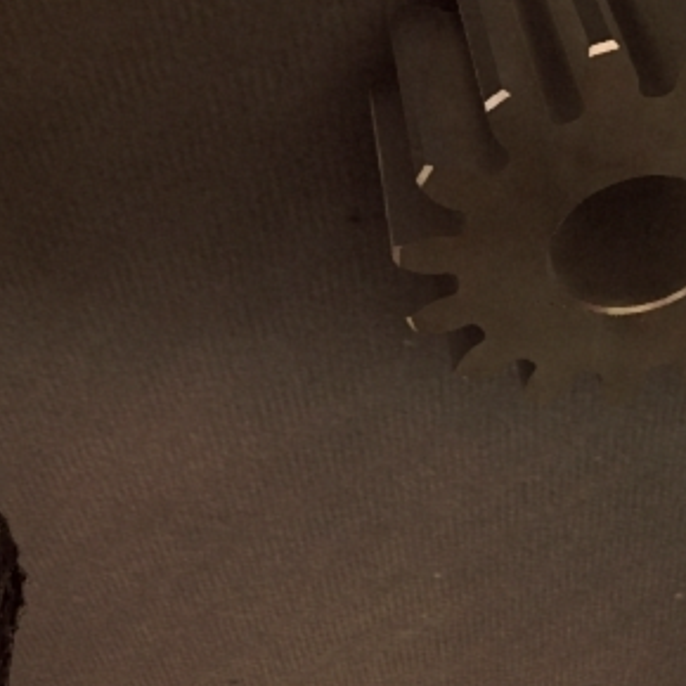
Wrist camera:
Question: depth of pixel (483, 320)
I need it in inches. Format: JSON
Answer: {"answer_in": 4.3}

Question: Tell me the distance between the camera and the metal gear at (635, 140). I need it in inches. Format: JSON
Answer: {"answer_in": 3.8}

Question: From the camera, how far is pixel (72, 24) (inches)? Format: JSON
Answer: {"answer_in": 4.5}

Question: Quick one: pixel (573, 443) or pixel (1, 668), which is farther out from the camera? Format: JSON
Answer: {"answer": "pixel (573, 443)"}

